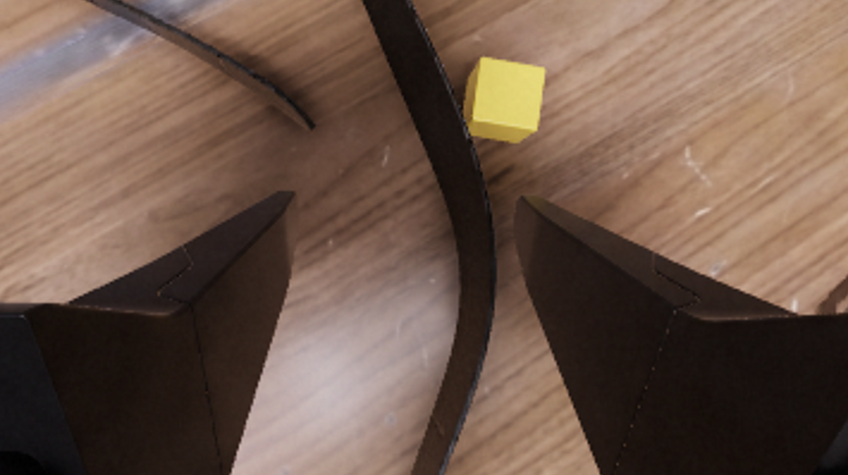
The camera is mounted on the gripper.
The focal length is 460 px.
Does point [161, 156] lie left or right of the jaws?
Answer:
Left.
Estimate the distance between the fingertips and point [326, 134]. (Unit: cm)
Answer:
9.6cm.
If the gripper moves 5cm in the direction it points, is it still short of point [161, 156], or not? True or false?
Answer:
True.
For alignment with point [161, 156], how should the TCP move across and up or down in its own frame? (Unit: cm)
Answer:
Left by 9.8cm; down by 2.0cm.
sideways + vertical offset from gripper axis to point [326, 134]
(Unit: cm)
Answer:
Left by 2.9cm; down by 1.3cm.
